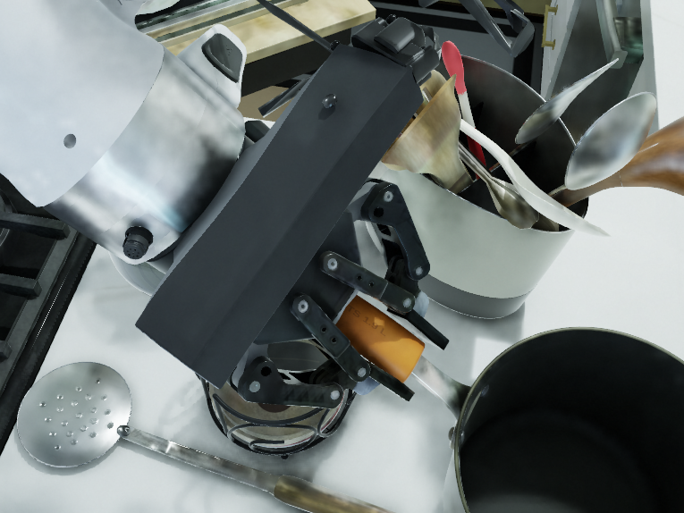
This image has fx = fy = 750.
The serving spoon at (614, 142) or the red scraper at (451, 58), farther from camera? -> the red scraper
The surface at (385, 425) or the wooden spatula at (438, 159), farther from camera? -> the surface at (385, 425)
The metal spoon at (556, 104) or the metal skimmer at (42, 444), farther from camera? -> the metal skimmer
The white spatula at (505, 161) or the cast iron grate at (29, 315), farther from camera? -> the cast iron grate
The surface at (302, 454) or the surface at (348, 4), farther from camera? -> the surface at (348, 4)
